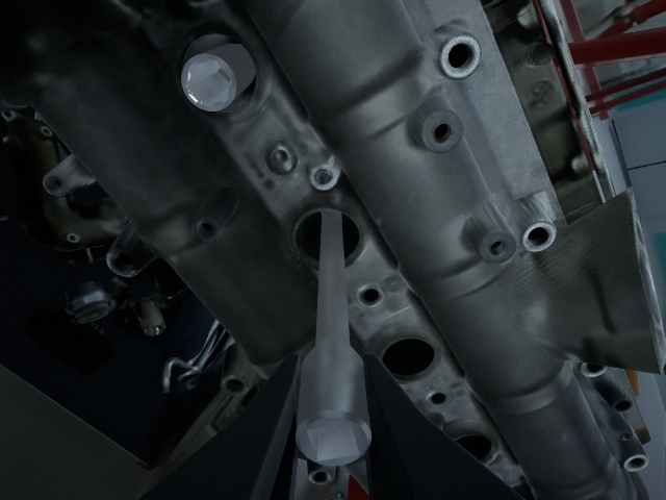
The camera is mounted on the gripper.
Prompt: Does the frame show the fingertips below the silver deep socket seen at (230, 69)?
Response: Yes.

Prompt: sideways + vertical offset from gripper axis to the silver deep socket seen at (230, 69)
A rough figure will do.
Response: 1 inch to the left, 3 inches up.

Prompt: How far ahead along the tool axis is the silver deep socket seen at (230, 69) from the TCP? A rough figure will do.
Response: 3 inches.

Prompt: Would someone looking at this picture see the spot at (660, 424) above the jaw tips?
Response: No.

